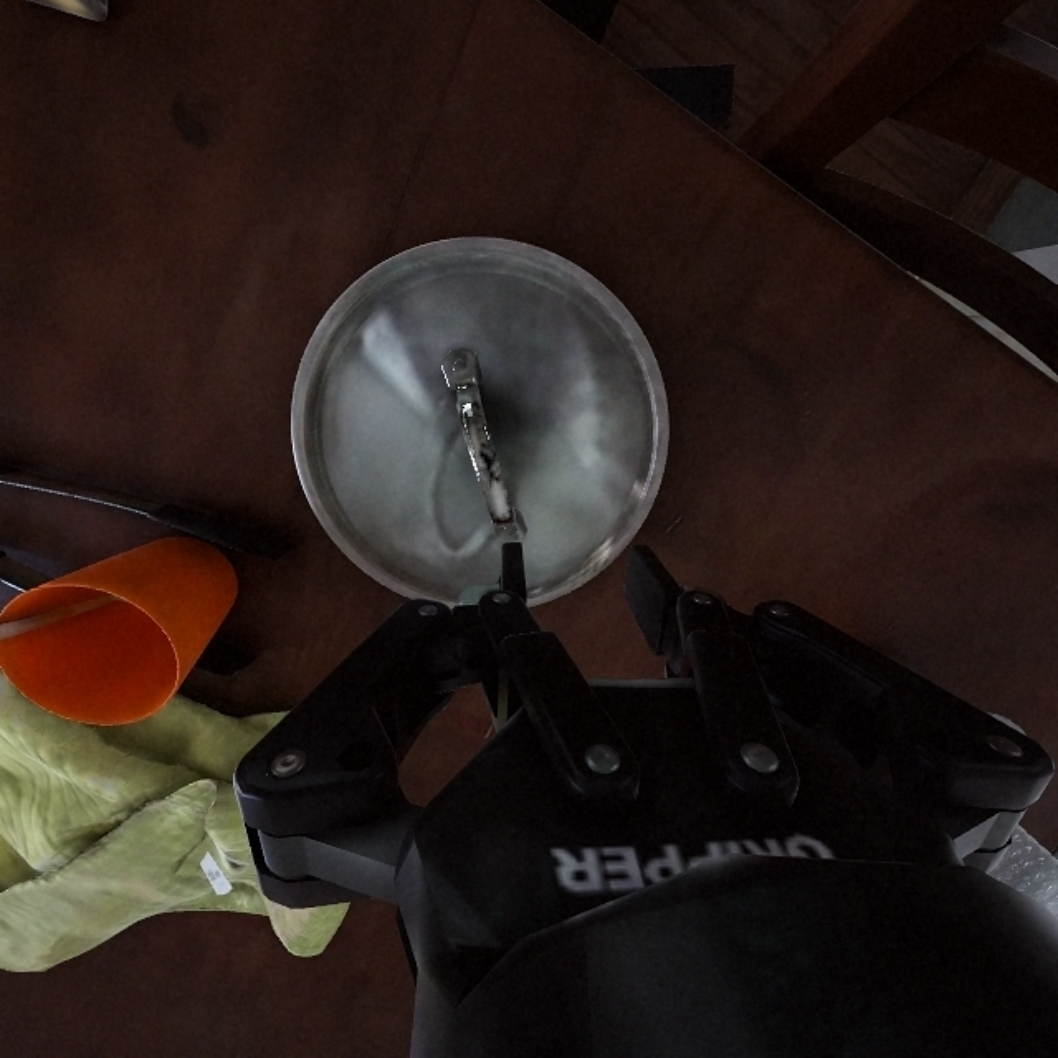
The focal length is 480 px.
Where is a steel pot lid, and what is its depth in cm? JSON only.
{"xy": [410, 437], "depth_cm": 24.2}
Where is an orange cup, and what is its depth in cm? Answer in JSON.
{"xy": [85, 660], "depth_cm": 25.1}
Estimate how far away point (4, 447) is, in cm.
26.4
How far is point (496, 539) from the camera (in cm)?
26.8
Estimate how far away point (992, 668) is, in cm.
38.6
